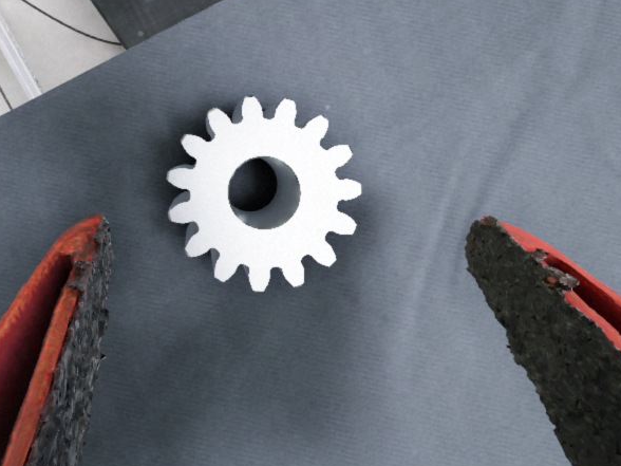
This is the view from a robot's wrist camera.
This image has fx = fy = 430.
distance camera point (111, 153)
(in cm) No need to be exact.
Close to 11 cm.
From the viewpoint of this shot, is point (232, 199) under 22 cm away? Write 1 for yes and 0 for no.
1
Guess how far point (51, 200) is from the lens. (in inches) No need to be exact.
Roughly 4 in from the viewpoint.
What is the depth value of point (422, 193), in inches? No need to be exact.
5 in from the camera.
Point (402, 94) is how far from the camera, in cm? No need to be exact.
Roughly 12 cm.
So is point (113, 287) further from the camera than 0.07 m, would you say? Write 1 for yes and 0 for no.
1
